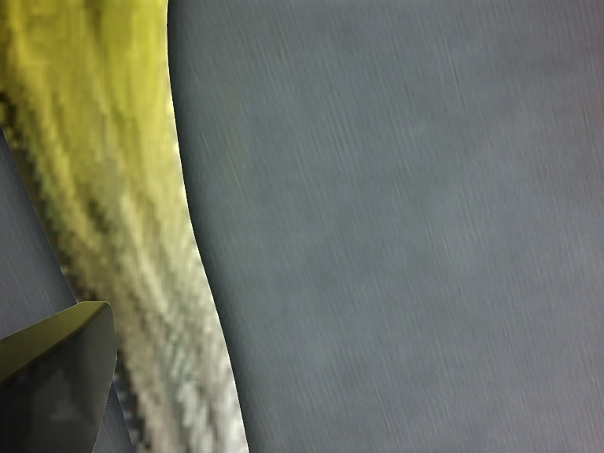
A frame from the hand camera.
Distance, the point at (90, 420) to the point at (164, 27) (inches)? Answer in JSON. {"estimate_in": 2.5}
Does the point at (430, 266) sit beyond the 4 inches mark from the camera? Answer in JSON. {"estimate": true}
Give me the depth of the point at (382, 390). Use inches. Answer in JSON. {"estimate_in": 6.2}
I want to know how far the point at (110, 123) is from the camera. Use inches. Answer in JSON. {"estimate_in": 4.4}
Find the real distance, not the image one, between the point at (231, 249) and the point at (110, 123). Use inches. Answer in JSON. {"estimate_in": 1.7}
